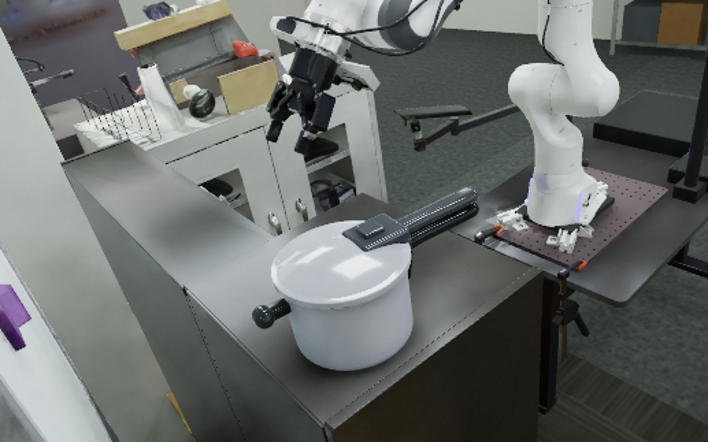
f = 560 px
1. I'd like the distance from the camera to the white cylinder at (173, 118).
Approx. 1.65 m
2. how far is it the tan rectangular panel at (248, 93) to pixel (547, 219)
Approx. 0.96 m
3. what is distance of pixel (670, 210) to the camera
Approx. 1.45 m
4. What distance separates the tan rectangular panel at (248, 93) from the camera?
Approx. 1.73 m
5. Estimate how far from the lens pixel (263, 274) is.
Approx. 0.67 m
6. Give me the range from the camera to pixel (366, 311).
Approx. 0.47 m
7. Taking depth into account, what's the distance between the white cylinder at (173, 118) and pixel (366, 311)?
Approx. 1.36 m
